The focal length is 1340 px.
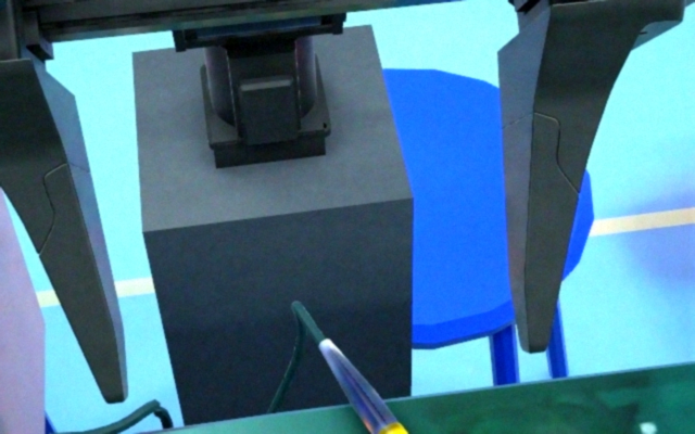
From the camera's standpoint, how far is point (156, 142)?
0.722 meters

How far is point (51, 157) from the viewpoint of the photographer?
0.268 meters

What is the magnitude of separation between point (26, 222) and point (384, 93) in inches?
19.11

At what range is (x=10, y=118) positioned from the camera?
262mm

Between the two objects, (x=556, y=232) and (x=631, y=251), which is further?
(x=631, y=251)

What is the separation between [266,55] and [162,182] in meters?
0.096

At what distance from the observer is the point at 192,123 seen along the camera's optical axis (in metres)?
0.731

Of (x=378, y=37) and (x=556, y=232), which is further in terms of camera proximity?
(x=378, y=37)

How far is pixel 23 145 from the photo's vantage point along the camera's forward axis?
0.875 ft

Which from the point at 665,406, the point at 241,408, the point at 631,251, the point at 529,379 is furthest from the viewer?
the point at 631,251

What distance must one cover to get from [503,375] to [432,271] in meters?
0.113

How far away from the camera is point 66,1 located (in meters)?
0.279

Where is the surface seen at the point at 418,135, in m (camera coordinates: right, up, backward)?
(0.061, 0.070, -1.142)

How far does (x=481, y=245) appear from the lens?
3.470ft

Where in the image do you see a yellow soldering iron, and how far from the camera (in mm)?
(381, 424), 581 mm

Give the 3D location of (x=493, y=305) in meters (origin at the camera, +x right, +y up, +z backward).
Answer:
(0.111, -0.067, -1.018)

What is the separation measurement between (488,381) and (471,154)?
17.64 inches

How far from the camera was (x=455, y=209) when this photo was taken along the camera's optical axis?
108.4 cm
